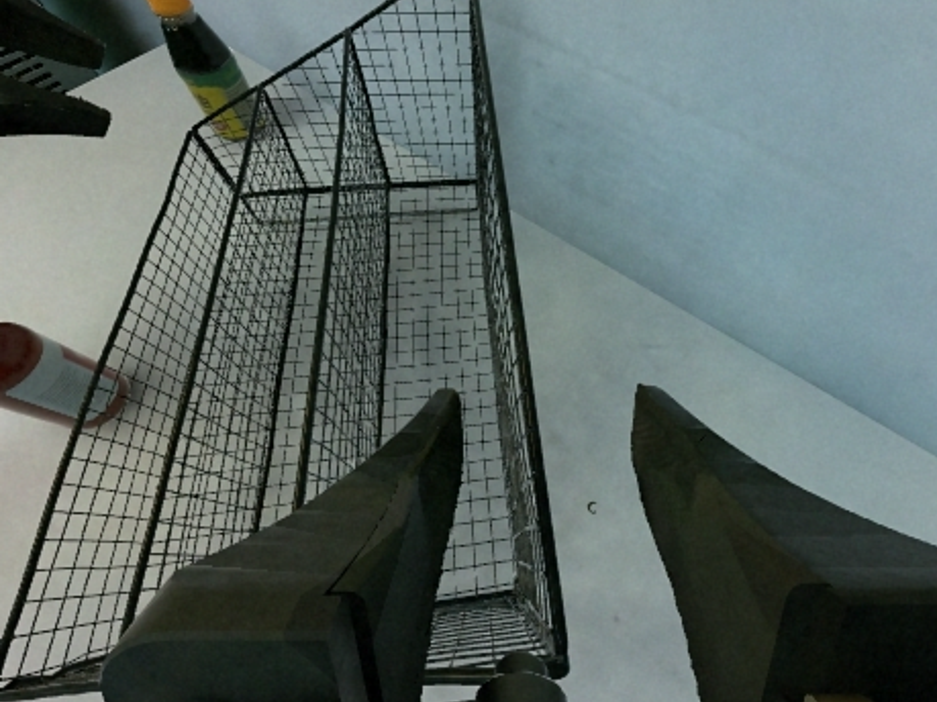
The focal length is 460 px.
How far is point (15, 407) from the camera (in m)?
0.301
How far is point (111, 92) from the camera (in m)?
0.550
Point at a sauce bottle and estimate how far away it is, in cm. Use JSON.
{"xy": [194, 49], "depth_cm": 43.1}
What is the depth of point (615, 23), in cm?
28.2
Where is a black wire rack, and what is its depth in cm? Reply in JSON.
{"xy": [11, 692], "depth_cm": 18.7}
